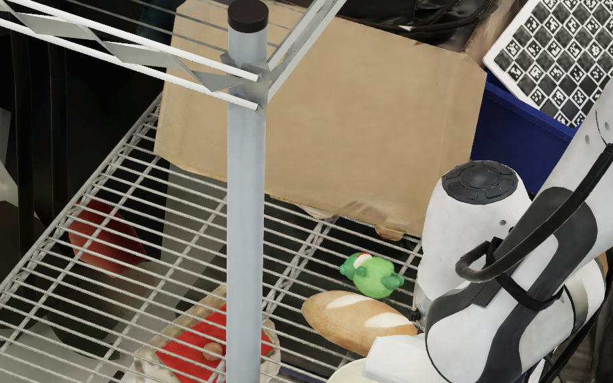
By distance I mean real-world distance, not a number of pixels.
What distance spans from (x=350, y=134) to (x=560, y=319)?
1.963ft

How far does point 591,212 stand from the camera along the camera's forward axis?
1851 mm

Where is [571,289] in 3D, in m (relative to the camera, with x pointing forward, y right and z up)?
(2.015, 0.235, -0.087)

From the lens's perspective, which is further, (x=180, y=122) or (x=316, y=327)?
(x=180, y=122)

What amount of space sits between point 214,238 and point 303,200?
0.375 feet

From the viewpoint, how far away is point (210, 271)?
10.043ft

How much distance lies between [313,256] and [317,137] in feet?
1.769

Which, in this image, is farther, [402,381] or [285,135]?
[285,135]

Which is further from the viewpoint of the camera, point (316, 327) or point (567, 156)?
point (316, 327)

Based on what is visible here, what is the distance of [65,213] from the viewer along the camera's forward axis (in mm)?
2575

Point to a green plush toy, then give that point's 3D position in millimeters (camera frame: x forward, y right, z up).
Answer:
(377,275), at (2475, 77, -92)

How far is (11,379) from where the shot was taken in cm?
337.4

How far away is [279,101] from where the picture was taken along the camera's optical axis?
8.444 feet

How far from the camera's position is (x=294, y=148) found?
2.581m

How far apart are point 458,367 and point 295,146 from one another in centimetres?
64.6

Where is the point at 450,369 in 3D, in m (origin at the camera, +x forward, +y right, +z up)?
(1.993, 0.127, -0.156)

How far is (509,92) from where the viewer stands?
264.2 cm

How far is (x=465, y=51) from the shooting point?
2.503 meters
